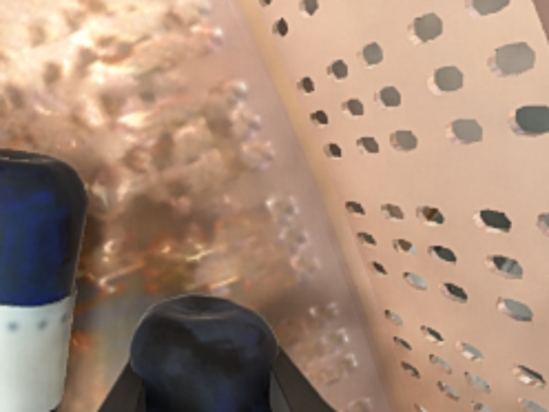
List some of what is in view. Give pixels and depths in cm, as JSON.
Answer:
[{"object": "banded roll", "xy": [5, 390], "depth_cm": 11.3}]

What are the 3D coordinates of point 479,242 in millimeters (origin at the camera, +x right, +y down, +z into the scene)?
(38, 7, 95)

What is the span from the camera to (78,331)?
0.152 meters

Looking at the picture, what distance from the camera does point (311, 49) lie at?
0.120m

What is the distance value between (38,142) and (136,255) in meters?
0.043

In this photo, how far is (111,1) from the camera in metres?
0.139

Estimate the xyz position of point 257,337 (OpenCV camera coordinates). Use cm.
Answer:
(-0.3, 2.8, 11.2)

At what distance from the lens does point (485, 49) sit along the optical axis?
0.073 metres

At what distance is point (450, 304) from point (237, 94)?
7.9 centimetres

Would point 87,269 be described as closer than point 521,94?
No

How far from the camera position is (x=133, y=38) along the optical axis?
5.55 inches

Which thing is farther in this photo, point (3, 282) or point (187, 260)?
point (187, 260)

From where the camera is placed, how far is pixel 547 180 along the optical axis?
73 mm

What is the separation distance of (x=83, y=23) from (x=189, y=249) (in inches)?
2.82

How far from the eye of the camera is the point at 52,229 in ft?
0.371

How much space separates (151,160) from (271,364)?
67 millimetres

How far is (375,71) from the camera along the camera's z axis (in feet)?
0.334
